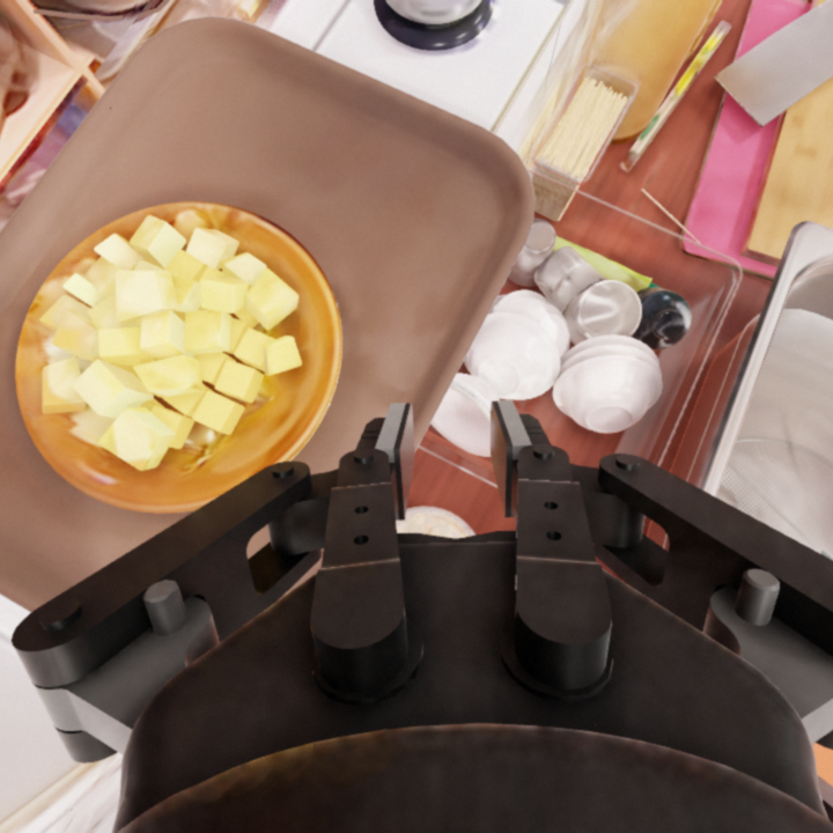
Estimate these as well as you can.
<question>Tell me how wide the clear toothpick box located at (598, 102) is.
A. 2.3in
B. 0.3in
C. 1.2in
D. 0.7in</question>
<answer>A</answer>
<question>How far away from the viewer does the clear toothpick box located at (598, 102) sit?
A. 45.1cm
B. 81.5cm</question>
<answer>A</answer>
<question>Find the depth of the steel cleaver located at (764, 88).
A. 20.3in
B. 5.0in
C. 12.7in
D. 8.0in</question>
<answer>A</answer>
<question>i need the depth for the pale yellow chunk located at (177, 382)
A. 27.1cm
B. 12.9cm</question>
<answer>A</answer>
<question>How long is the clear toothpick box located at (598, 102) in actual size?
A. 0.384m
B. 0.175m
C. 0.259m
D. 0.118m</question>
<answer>D</answer>
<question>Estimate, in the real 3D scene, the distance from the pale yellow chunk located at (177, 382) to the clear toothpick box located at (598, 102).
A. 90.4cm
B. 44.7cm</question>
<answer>B</answer>
